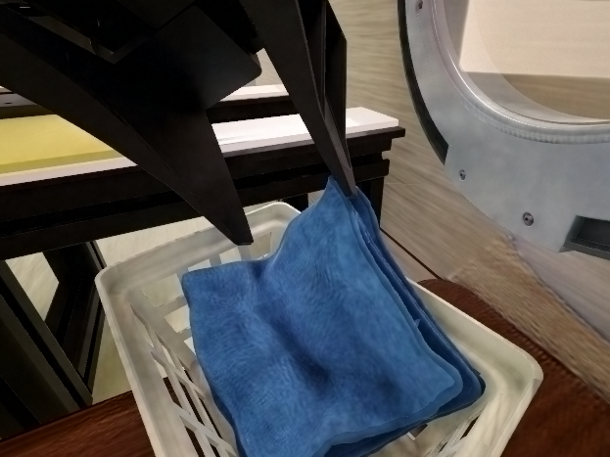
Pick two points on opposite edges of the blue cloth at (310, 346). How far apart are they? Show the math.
True span ≈ 9.6 cm
Endpoints: (216, 407), (410, 283)
Span in the image = √((410 − 216)² + (407 − 283)²) = 230 px
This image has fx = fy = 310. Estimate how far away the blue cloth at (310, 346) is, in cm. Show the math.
Depth = focal length × true span ÷ span in the image = 310 × 9.6 ÷ 230 = 12.9 cm
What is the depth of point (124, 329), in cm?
12.1
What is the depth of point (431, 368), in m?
0.108
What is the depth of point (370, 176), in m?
0.260
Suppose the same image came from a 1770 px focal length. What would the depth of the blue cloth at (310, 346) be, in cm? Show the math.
Depth = focal length × true span ÷ span in the image = 1770 × 9.6 ÷ 230 = 73.9 cm
